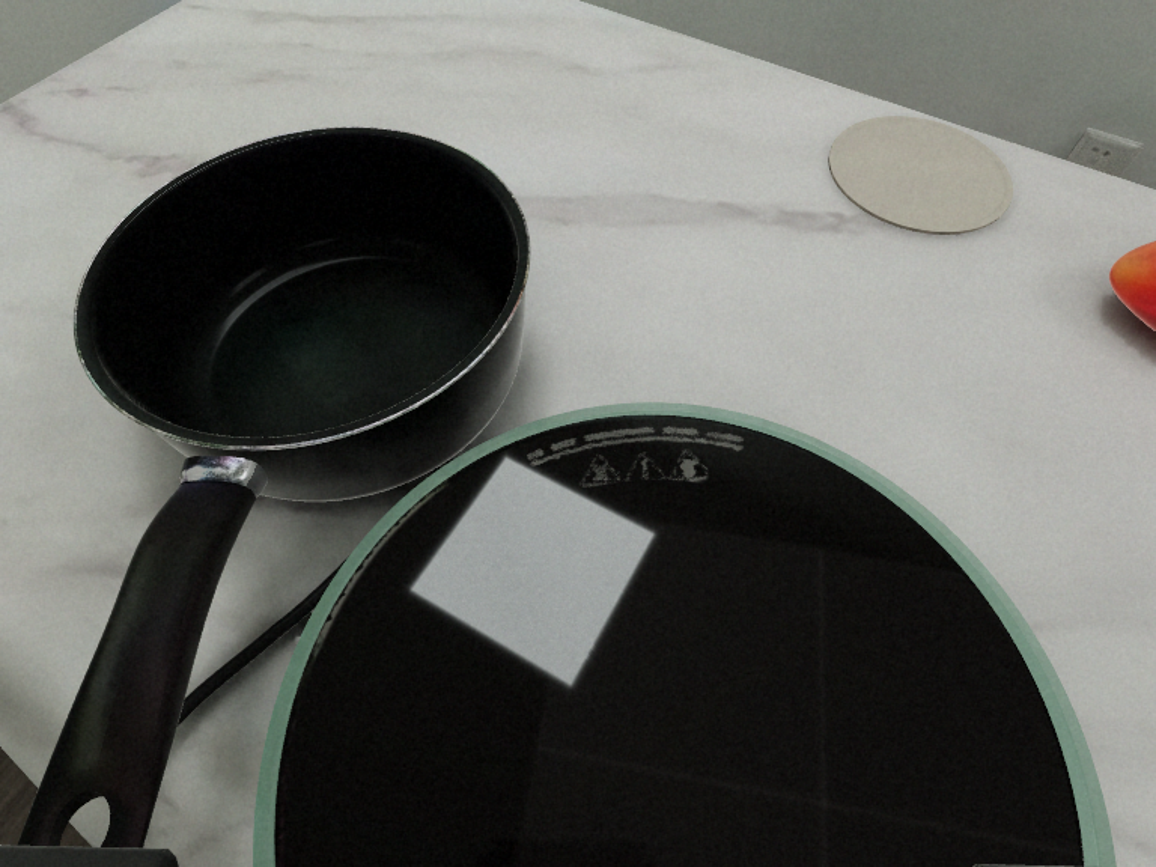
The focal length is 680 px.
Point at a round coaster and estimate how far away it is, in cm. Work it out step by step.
Pixel: (882, 176)
Endpoints: (829, 152), (1011, 198)
Size in pixels = √((1011 − 829)² + (198 − 152)²) = 188 px
Real size ≈ 12.3 cm
Depth = focal length × real size / size in pixels = 680 × 12.3 / 188 = 44.5 cm
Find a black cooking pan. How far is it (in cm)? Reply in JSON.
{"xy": [321, 294], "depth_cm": 40.3}
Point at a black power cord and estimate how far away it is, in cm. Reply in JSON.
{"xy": [191, 699], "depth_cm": 27.7}
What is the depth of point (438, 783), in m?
0.209
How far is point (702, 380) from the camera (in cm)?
37.8
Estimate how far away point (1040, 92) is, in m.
1.092
